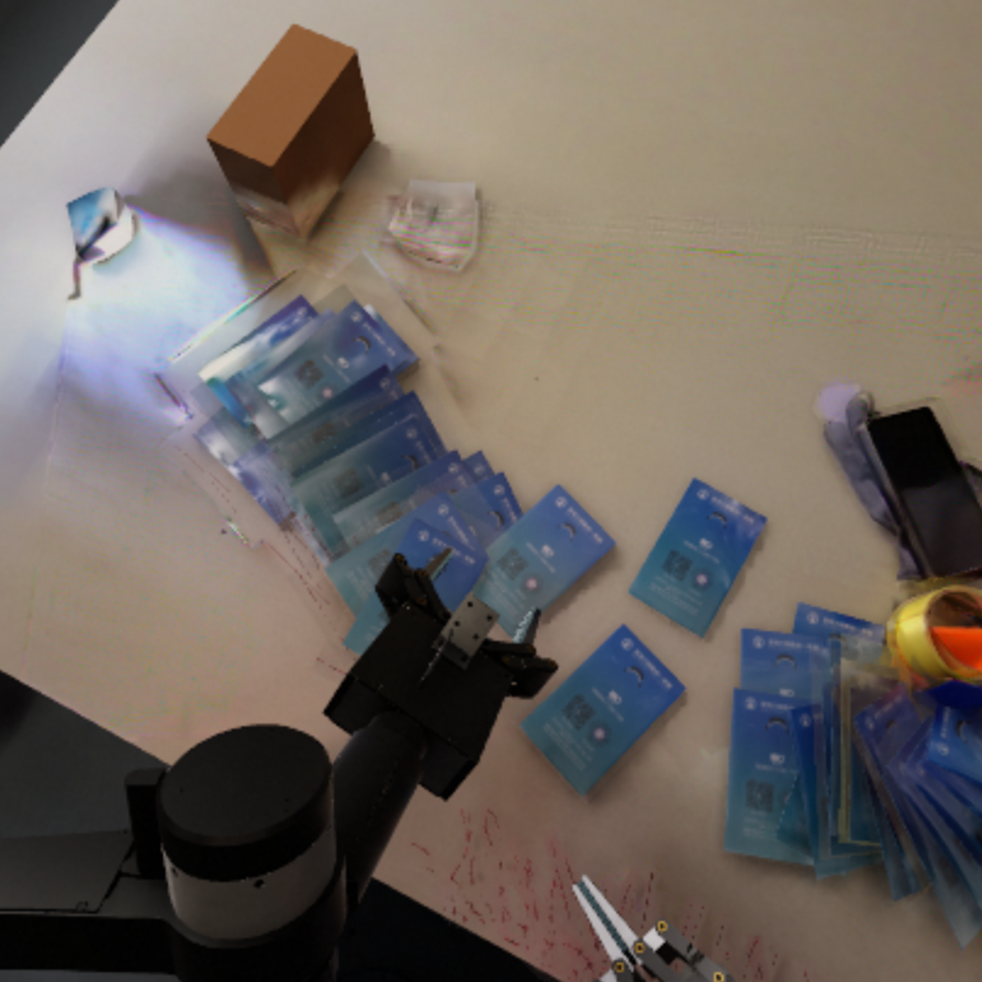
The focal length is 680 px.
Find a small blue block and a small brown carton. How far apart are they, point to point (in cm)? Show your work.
Small blue block: at (101, 235), depth ~ 73.6 cm
Small brown carton: at (308, 74), depth ~ 67.6 cm
Gap in the image plane ~ 27.6 cm
Depth gap = 73.6 - 67.6 = 6.0 cm
Total distance = sqrt(gap in the image plane**2 + depth gap**2) = sqrt(27.6**2 + 6.0**2) = 28.2 cm
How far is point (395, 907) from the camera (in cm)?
100.1
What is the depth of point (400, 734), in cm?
38.1
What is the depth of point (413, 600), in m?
0.49
